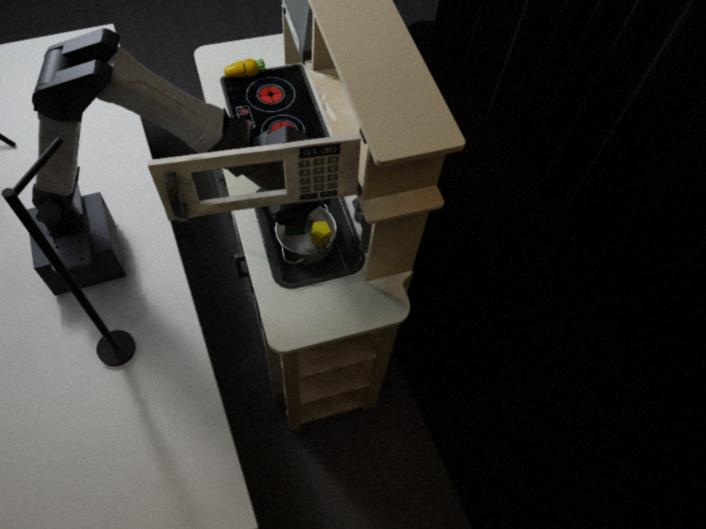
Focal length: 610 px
Determine whether the yellow pentagonal block @ (317, 240) is positioned at a distance of less than 0.7 metres from the camera. Return a boolean.
False
Determine whether the toy carrot @ (257, 65) is positioned at a distance of less than 2 metres from the camera. Return a boolean.
True
Determine whether the microwave door @ (233, 183) is positioned at a distance of less than 0.44 metres from the camera. Return a boolean.
False
Determine whether the surface at (262, 49) is positioned at a distance of less than 2.7 metres from the camera. Return a boolean.
True
Determine whether the surface at (58, 70) is positioned at a distance of less than 0.5 metres from the camera. Return a boolean.
False
